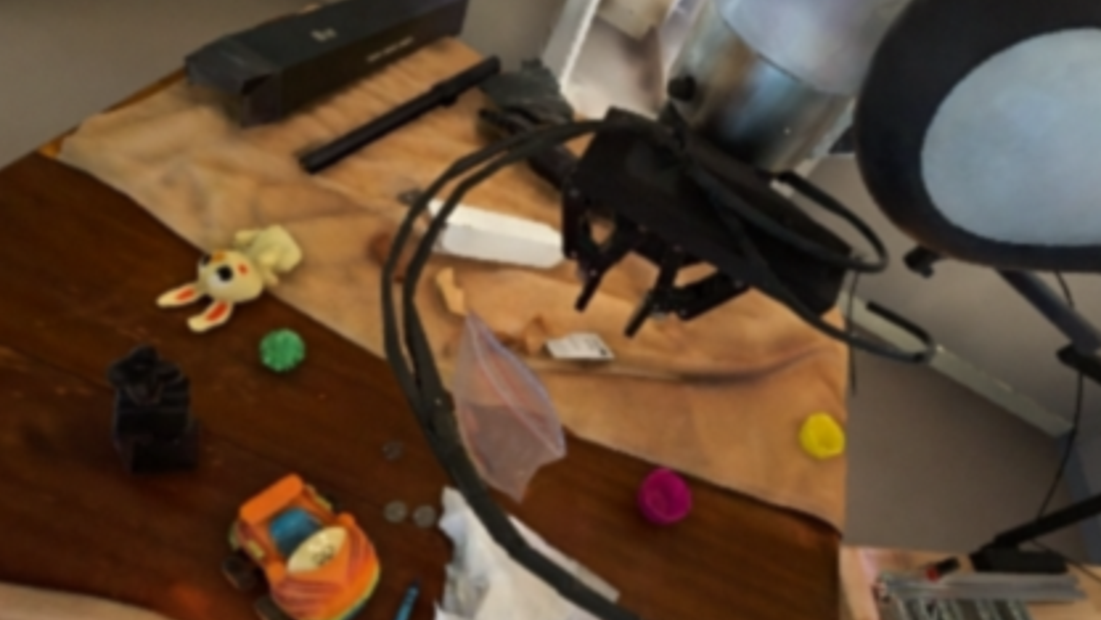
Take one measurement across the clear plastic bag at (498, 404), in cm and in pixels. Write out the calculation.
Real size ≈ 15.3 cm
Endpoints: (463, 334), (533, 473)
Size in pixels = √((533 - 463)² + (473 - 334)²) = 156 px
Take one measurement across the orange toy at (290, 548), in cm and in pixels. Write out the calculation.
Real size ≈ 12.2 cm
Endpoints: (249, 502), (351, 615)
Size in pixels = √((351 - 249)² + (615 - 502)²) = 152 px
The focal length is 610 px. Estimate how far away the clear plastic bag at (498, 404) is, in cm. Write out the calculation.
Depth = focal length × real size / size in pixels = 610 × 15.3 / 156 = 59.8 cm
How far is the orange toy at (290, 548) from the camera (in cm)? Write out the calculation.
Depth = focal length × real size / size in pixels = 610 × 12.2 / 152 = 49.0 cm
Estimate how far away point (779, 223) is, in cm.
27.5
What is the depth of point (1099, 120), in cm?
16.1
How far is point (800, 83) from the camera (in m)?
0.272
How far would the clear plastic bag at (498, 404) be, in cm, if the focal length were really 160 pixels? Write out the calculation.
Depth = focal length × real size / size in pixels = 160 × 15.3 / 156 = 15.7 cm
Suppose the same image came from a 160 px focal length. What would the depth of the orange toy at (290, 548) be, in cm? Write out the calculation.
Depth = focal length × real size / size in pixels = 160 × 12.2 / 152 = 12.8 cm
